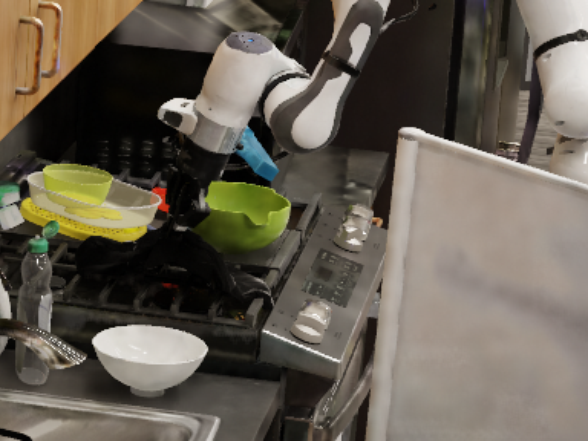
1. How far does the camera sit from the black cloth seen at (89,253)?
~4.48 m.
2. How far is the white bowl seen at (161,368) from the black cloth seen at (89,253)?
~0.27 m.
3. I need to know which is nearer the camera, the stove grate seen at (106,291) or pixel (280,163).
The stove grate seen at (106,291).
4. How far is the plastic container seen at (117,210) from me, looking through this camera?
~4.75 m.
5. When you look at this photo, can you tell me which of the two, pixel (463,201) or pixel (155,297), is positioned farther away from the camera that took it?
Pixel (155,297).
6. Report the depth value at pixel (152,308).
~4.52 m.
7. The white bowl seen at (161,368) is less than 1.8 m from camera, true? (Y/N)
N.
